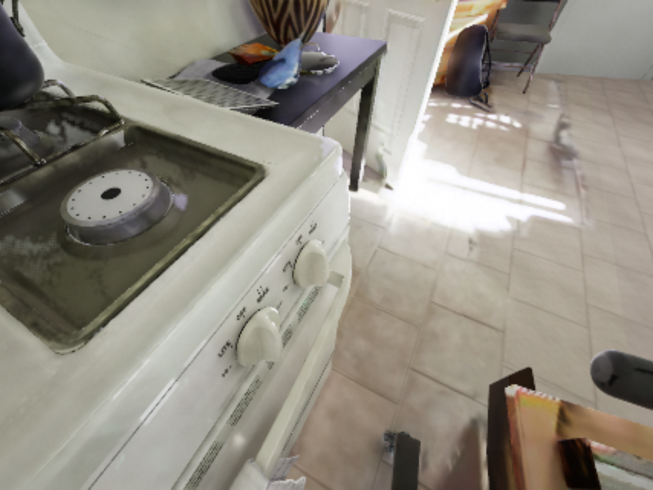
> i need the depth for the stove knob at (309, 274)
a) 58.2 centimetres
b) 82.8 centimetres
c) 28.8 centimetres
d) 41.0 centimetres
c
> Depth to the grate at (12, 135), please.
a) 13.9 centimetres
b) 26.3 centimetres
b
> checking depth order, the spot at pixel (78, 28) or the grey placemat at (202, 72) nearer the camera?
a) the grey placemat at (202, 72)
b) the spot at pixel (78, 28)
b
